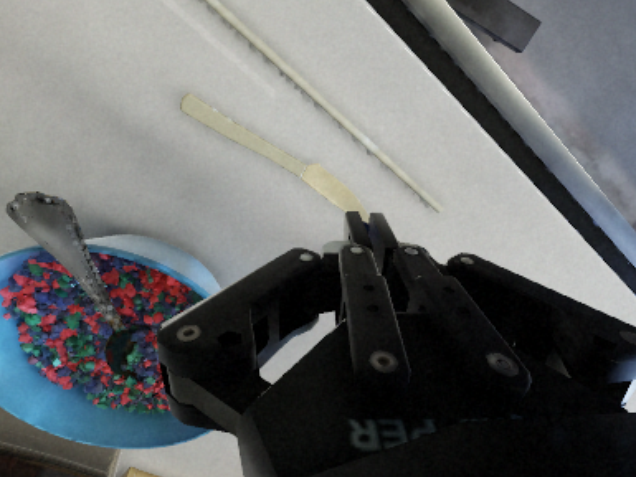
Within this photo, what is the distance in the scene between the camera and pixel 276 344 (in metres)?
0.113

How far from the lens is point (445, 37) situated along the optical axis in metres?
0.251

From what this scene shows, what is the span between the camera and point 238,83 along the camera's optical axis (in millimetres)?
212

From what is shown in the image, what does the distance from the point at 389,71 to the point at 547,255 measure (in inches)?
7.37

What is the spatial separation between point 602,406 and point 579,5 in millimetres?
1251

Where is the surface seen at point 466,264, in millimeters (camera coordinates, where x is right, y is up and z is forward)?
(51, -9, 121)

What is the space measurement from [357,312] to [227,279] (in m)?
0.204

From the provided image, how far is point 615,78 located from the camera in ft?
3.414

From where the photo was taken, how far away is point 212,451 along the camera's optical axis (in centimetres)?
37.8

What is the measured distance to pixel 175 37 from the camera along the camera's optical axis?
0.200 metres

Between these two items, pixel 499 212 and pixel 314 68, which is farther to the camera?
pixel 499 212

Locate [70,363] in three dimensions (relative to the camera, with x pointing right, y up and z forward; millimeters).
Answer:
(-178, -91, 256)

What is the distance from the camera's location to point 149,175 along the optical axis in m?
0.235

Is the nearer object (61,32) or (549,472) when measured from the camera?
(549,472)

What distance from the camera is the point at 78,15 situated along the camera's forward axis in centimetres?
19.4

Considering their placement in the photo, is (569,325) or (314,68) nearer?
(569,325)

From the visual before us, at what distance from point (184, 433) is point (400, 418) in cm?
25.6
